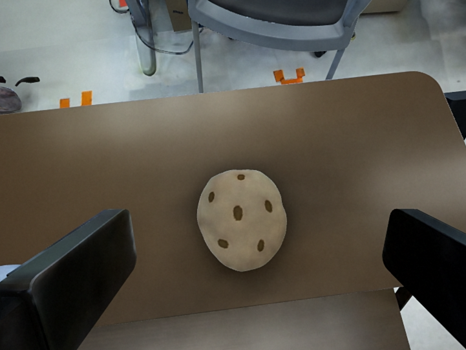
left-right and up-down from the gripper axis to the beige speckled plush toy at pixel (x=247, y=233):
0.3 centimetres left and 1.3 centimetres down.
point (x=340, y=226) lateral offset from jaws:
5.7 centimetres right.
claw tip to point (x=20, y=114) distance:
19.4 centimetres.
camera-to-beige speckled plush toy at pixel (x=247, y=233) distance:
10.8 centimetres.
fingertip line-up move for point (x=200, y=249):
3.1 centimetres left and 3.6 centimetres down.
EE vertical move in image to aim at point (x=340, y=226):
Down.
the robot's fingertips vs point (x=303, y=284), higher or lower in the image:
Higher.
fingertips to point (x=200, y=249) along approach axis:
3.9 centimetres.
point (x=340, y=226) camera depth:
14.3 centimetres.
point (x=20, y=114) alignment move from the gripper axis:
16.7 centimetres left and 4.4 centimetres up.
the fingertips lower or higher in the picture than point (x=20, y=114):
Lower.
